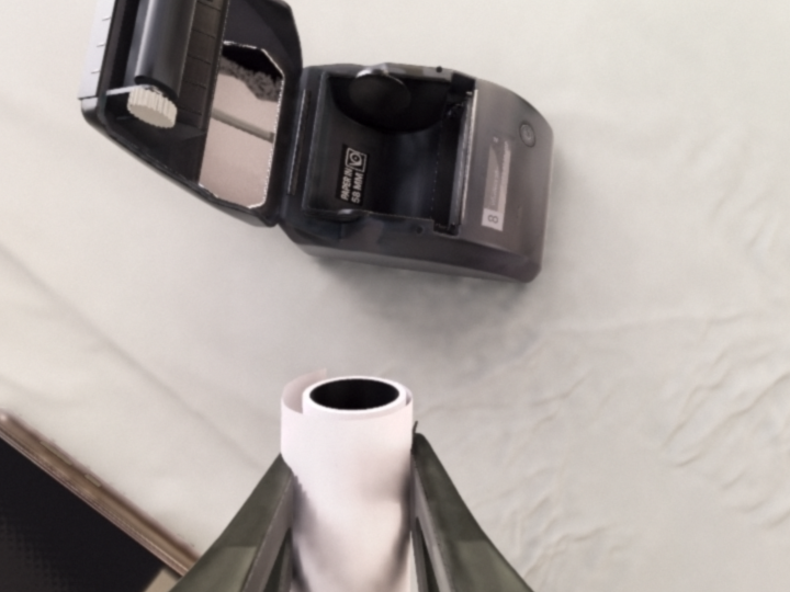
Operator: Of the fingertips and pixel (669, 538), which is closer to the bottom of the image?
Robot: Pixel (669, 538) is nearer the bottom of the image than the fingertips.
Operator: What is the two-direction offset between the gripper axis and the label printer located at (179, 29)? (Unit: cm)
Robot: To line the gripper up with the label printer located at (179, 29) in its own frame, it should move 4 centimetres left and 10 centimetres up.
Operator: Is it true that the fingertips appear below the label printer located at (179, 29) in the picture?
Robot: Yes.
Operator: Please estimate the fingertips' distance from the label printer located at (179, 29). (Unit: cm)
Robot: The Euclidean distance from the gripper fingertips to the label printer located at (179, 29) is 12 centimetres.
